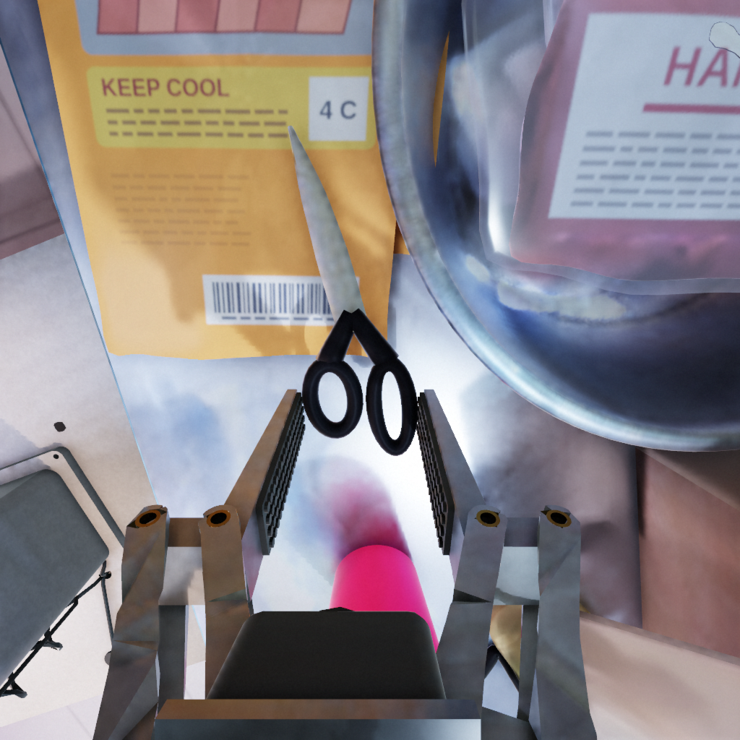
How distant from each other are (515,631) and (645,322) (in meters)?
0.220

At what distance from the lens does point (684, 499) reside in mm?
218

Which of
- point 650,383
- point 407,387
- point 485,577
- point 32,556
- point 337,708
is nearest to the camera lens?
point 337,708

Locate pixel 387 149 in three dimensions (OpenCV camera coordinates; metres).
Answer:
(0.006, -0.071, 0.128)

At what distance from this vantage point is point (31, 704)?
593 millimetres

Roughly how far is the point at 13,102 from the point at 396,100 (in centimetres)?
88.8

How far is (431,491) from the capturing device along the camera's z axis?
140mm

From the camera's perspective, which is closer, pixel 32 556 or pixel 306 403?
pixel 306 403

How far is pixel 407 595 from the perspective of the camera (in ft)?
0.737

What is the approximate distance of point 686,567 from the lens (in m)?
0.228

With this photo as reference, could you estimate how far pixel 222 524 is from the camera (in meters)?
0.102

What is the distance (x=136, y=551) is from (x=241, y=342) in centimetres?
13.0

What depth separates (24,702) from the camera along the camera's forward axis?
592 mm

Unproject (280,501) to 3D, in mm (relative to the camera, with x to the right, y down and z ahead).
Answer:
(-30, 44, 135)

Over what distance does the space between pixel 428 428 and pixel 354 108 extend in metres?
0.144

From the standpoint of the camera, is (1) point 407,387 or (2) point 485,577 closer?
(2) point 485,577

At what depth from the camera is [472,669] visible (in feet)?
0.234
